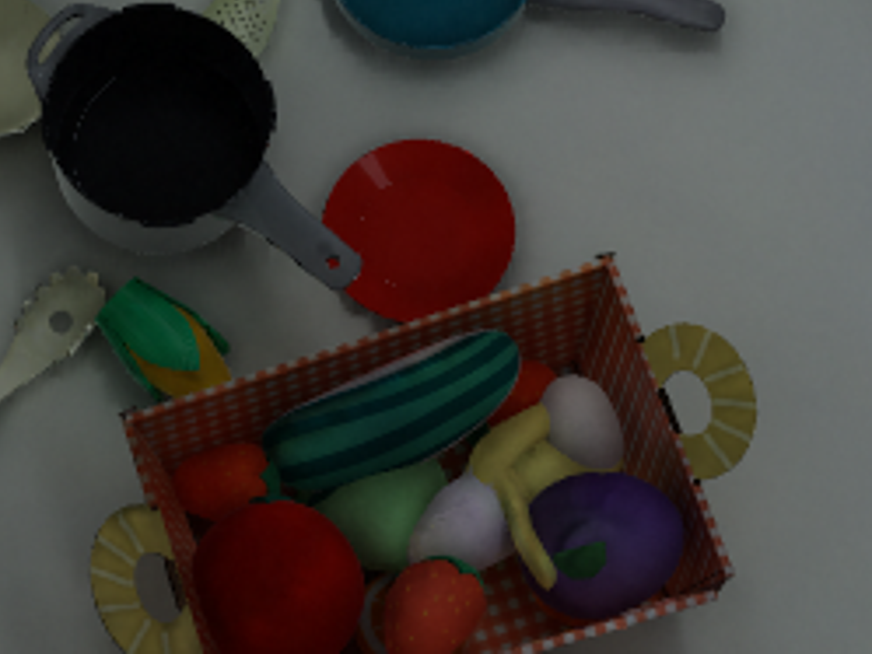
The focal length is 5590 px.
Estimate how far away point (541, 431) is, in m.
2.79
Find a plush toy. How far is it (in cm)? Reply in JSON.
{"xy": [478, 526], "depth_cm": 276.6}
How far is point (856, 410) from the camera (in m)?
2.85
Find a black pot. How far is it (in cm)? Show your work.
Position in the image: (148, 117)
Edges: (77, 213), (276, 112)
Size in the image = √((276 - 77)² + (213 - 112)²) = 223 px
Actual size ≈ 11.7 cm
Depth = focal length · actual size / size in the image = 5590 · 11.7 / 223 = 293.3 cm
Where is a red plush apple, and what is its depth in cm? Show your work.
Position in the image: (260, 592)
Edges: (193, 575), (363, 575)
Size in the image = 363 - 193 = 170 px
Actual size ≈ 8.3 cm
Depth = focal length · actual size / size in the image = 5590 · 8.3 / 170 = 272.9 cm
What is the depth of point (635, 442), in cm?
280.1
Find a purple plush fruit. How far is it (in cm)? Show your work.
Position in the image: (579, 522)
Edges: (543, 545), (682, 545)
Size in the image = 682 - 543 = 139 px
Actual size ≈ 6.8 cm
Depth = focal length · actual size / size in the image = 5590 · 6.8 / 139 = 273.5 cm
